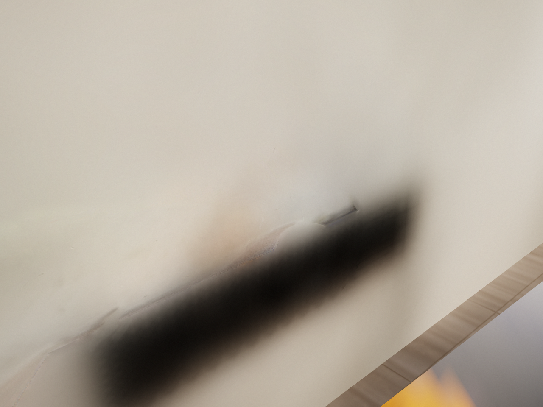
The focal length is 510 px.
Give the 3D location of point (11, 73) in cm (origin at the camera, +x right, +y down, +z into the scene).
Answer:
(-39.6, -19.8, 77.2)

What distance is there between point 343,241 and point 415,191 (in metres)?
0.34

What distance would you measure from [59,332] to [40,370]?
0.08 meters

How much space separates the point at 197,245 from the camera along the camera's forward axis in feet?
3.65

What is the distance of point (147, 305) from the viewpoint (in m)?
1.07

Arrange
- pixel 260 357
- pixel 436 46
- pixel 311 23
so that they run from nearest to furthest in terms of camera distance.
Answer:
pixel 311 23 < pixel 260 357 < pixel 436 46

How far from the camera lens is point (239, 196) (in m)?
1.15

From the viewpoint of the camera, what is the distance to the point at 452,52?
153.6 cm

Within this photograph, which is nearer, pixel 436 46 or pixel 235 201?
pixel 235 201

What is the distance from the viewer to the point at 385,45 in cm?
132.4

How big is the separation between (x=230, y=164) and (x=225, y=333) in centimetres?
43.6

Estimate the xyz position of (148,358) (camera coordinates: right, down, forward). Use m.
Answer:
(-0.271, 0.343, 1.119)

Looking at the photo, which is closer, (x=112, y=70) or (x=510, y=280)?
(x=112, y=70)

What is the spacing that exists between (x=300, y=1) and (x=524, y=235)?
183.4cm

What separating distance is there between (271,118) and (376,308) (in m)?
0.86

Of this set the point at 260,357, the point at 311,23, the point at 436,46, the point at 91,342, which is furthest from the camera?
the point at 436,46

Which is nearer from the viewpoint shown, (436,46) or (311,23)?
(311,23)

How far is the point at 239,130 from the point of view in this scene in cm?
109.2

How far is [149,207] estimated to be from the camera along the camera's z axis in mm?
1003

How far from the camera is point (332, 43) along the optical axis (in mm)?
1195

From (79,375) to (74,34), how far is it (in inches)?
25.66

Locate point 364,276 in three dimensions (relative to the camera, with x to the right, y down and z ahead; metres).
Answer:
(0.293, 0.229, 1.594)

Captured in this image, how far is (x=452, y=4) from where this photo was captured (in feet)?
4.80
